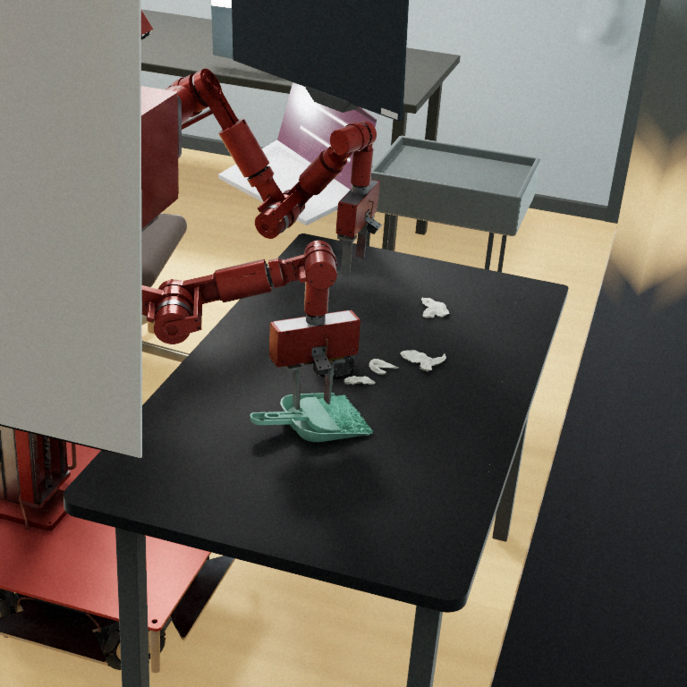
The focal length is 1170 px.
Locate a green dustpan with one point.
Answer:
(309, 431)

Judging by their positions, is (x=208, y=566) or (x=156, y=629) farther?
(x=208, y=566)

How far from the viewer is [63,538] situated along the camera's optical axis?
8.586 feet

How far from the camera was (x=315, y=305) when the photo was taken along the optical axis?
211.7 cm

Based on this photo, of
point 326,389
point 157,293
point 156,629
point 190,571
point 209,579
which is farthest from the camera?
point 209,579

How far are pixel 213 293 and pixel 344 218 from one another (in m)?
0.532

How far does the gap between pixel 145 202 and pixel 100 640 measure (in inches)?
41.82

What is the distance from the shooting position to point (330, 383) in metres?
2.224

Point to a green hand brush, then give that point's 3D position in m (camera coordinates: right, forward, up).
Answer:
(331, 417), at (-0.023, 2.232, -0.141)

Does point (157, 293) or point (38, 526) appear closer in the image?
point (157, 293)

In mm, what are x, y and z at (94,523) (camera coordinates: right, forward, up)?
(-568, 2668, -411)

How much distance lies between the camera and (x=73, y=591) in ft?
8.096

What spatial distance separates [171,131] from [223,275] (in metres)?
0.423

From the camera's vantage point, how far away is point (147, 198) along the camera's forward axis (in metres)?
2.265

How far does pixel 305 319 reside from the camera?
2158 millimetres

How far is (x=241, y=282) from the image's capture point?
6.686ft

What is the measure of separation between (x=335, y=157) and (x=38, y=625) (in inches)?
47.55

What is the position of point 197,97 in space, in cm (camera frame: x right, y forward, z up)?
(-31.5, 252.1, 53.0)

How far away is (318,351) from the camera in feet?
7.093
